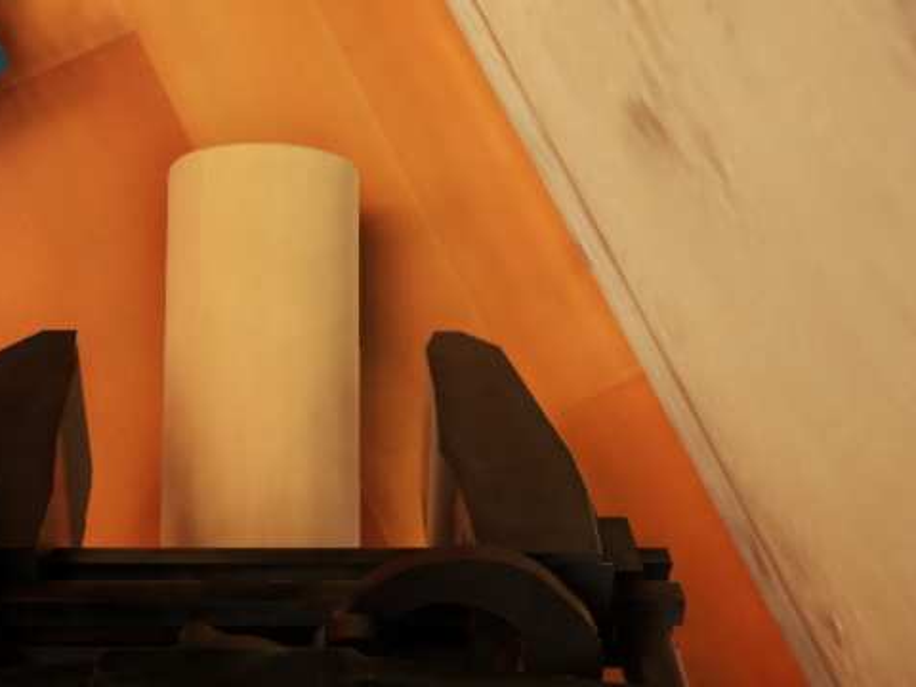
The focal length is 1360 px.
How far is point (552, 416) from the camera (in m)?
0.219
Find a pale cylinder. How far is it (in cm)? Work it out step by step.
Pixel: (291, 451)
Opposite edges: (164, 345), (358, 345)
Size in pixels = 358 - 164 = 194 px
Real size ≈ 2.8 cm
Depth = focal length · real size / size in pixels = 1360 · 2.8 / 194 = 19.6 cm
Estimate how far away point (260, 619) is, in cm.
15.1
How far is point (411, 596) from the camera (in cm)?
13.9
